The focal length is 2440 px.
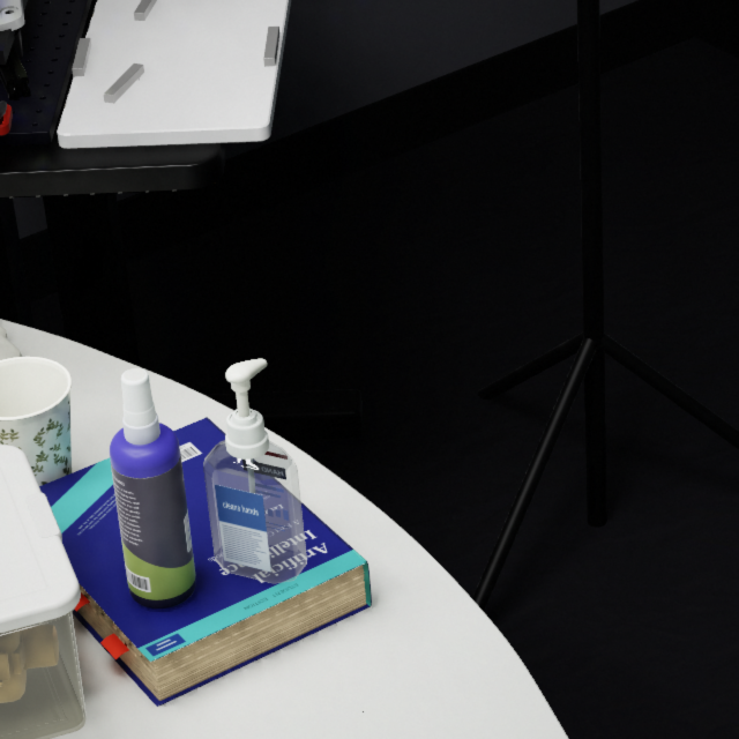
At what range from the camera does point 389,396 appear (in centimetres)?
331.8

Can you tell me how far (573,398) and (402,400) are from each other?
46.5cm

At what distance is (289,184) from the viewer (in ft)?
12.386

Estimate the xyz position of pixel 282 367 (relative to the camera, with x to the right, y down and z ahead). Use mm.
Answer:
(-121, -2, 3394)

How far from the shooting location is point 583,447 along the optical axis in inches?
125.64

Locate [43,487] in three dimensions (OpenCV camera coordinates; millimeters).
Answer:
(-255, 92, 1908)

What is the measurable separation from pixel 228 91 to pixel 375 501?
1.023 metres

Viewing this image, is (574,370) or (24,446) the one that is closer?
(24,446)

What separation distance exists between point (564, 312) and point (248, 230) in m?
0.538

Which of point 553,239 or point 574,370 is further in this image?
point 553,239

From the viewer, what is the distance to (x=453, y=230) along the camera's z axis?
3673 millimetres

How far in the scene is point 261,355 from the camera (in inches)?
134.80

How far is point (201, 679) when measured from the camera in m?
1.768

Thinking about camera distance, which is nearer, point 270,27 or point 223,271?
point 270,27

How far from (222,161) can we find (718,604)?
3.419 ft

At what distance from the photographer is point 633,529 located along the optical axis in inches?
119.70

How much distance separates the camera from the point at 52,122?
7.160 ft
